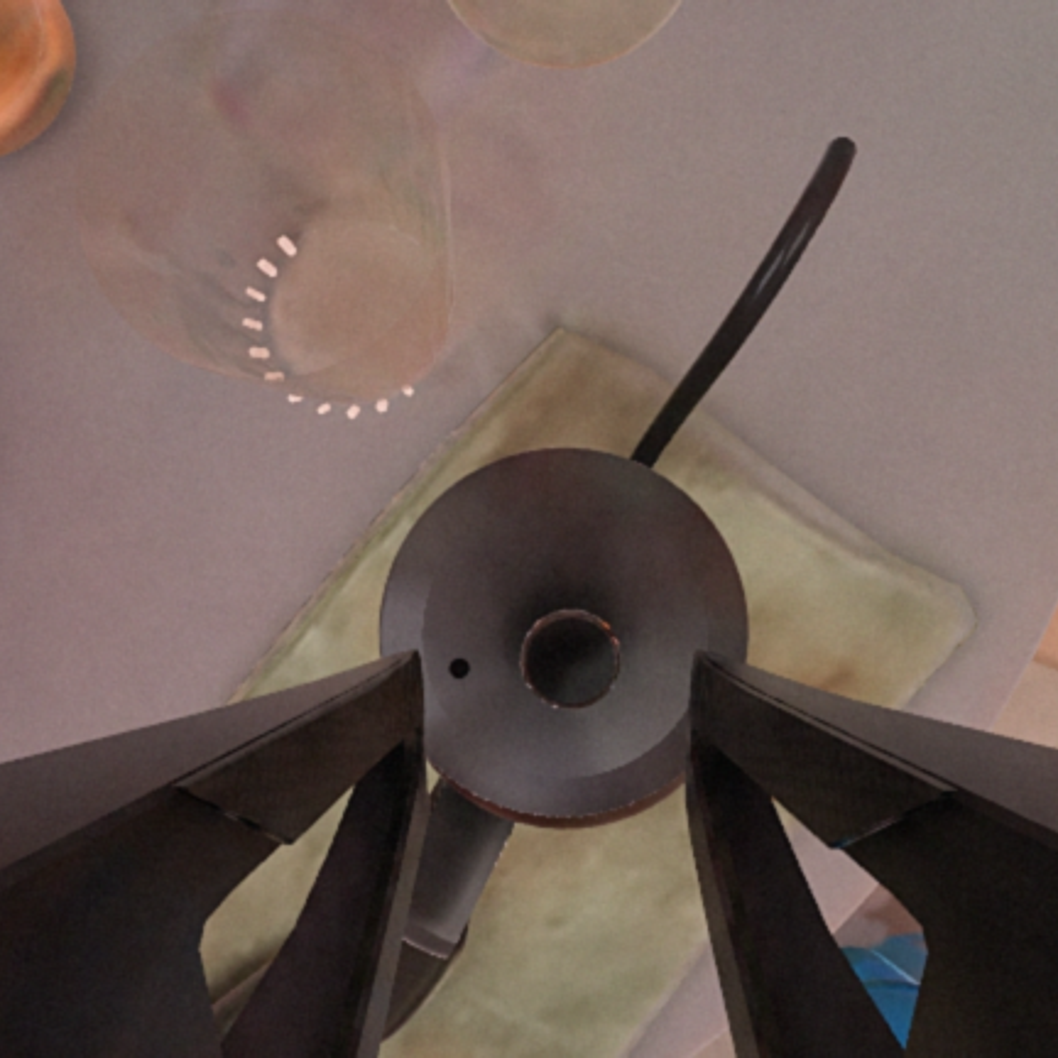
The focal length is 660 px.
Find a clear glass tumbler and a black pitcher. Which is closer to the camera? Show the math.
Clear glass tumbler: at (314, 241), depth ≈ 22.7 cm
Black pitcher: at (432, 924), depth ≈ 13.4 cm
Depths: 13.4 < 22.7
Answer: black pitcher
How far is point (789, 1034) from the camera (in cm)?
6.4
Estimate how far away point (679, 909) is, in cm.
21.7
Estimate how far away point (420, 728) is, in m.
0.09
